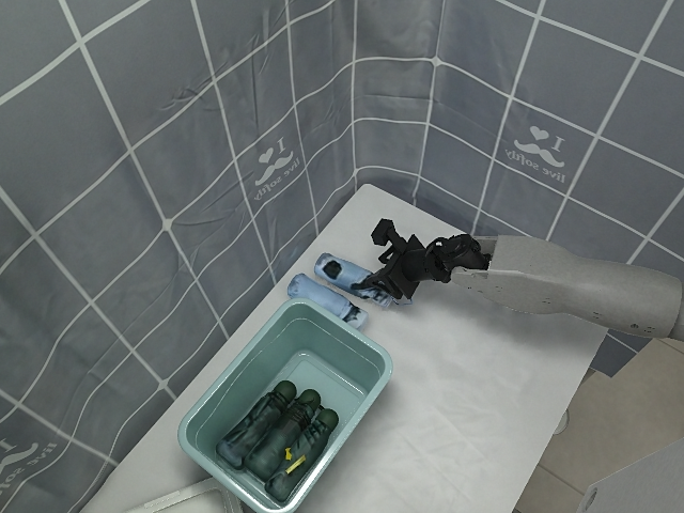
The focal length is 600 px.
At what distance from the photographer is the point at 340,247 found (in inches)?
51.00

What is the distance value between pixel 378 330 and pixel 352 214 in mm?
287

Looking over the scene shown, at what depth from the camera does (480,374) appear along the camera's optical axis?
115.1cm

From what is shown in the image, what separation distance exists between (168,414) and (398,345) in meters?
0.45

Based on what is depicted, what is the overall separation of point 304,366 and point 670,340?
56.72 inches

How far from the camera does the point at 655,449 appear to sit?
1810 mm

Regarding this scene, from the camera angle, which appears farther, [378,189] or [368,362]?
[378,189]

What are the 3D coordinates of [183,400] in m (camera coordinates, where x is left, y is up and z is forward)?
(0.296, -0.268, 1.119)

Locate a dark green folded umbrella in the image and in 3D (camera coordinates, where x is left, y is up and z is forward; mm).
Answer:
(271, 448), at (120, -328, 1025)

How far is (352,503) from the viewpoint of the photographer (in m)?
1.03

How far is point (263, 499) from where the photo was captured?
1026 millimetres

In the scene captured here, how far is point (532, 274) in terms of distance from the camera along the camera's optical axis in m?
0.91

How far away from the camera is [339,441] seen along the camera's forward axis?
90.8cm

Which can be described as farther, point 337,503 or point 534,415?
point 534,415

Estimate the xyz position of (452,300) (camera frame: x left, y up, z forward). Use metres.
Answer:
(-0.227, -0.091, 1.232)

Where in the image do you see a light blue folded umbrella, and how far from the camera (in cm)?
(339, 270), 121.0 cm

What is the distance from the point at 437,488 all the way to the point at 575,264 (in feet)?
1.49

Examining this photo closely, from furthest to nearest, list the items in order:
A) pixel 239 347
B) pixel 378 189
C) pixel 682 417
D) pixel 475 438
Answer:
pixel 682 417
pixel 378 189
pixel 239 347
pixel 475 438

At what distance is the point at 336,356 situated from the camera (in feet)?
3.62
